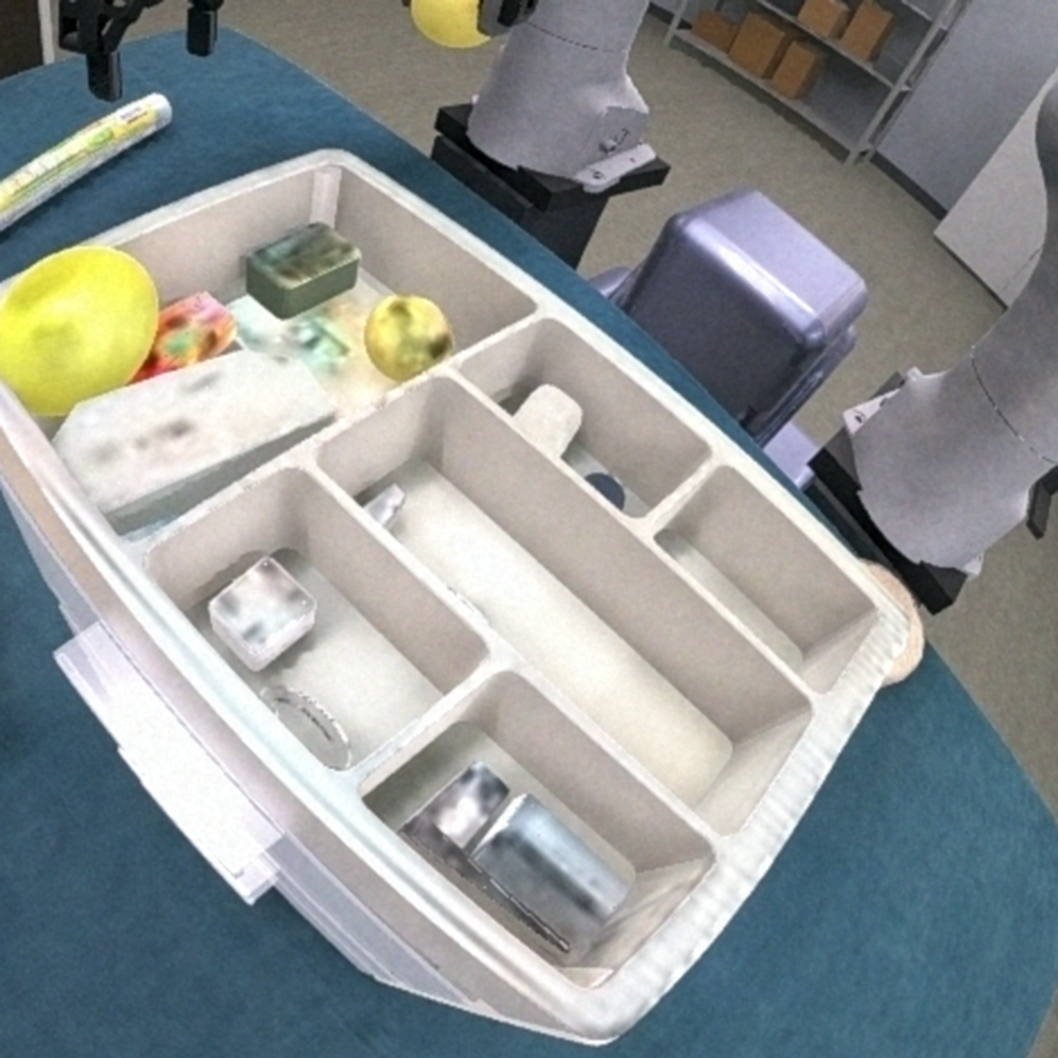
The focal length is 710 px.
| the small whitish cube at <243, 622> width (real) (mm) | 19 |
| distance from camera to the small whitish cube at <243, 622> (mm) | 135 |
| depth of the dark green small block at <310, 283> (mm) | 183 |
